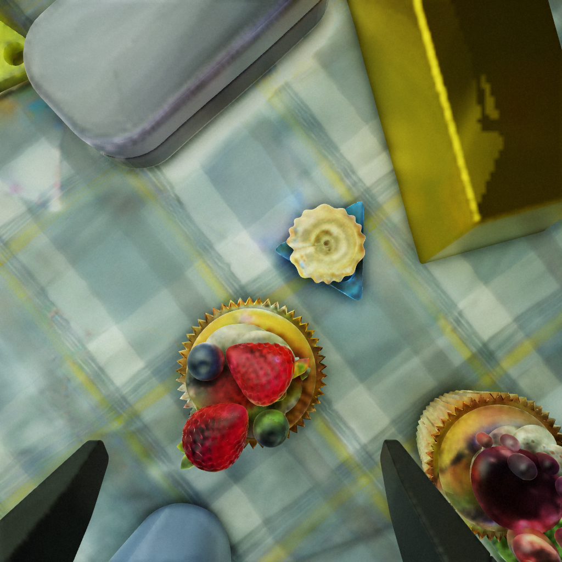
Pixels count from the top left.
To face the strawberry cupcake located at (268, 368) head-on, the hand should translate 0.7cm right and 1.2cm up.
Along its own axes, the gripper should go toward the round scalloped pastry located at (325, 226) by 3.4cm right and 4.0cm up.
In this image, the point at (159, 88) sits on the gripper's left.
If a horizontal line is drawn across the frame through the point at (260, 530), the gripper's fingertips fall above it.
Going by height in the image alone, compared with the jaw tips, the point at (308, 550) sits lower.
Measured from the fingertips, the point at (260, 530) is 11.3cm away.
